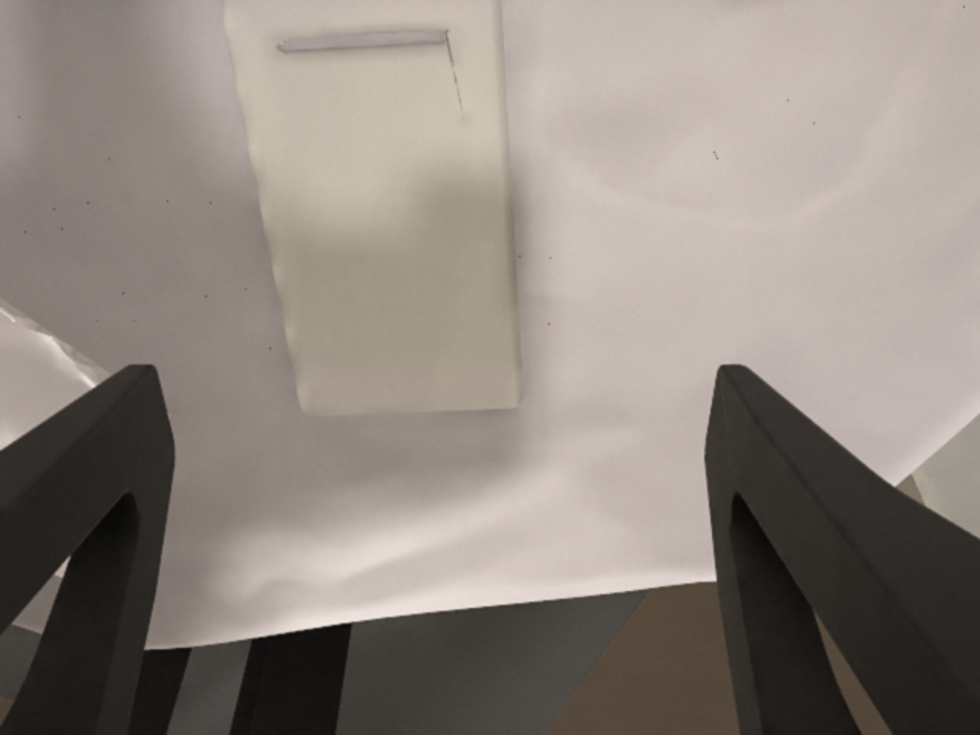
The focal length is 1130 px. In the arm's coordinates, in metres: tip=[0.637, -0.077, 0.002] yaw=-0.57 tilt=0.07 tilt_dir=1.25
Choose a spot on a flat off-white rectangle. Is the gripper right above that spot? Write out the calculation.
Flat off-white rectangle: pixel (374, 215)
Going straight down, the gripper lands at: (462, 144)
Error right in the image ≈ -0.015 m
Error up in the image ≈ -0.013 m
Image right, in the arm's axes = (cos(yaw), sin(yaw)) = (cos(-0.57), sin(-0.57)) = (0.842, -0.540)
Image up, in the arm's axes = (-sin(yaw), cos(yaw)) = (0.540, 0.842)
Move = error right × image right + error up × image up = -0.015 × (0.842, -0.540) + (-0.013) × (0.540, 0.842) = (-0.020, -0.003) m
New position = tip + move = (0.637, -0.077) + (-0.020, -0.003) = (0.617, -0.080) m
Length of the move = √((-0.020)² + (-0.003)²) = 0.02022 m
Lined up (within 0.02 m)? 0.02022 ≥ 0.02, so no
